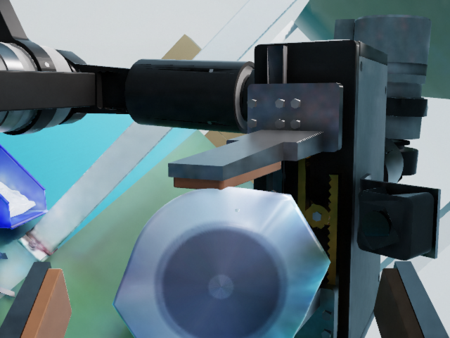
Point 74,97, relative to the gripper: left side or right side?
left
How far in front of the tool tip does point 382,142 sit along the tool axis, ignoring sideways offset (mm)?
153
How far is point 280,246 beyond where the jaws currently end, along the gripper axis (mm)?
12
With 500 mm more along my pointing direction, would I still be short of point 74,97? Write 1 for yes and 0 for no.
0
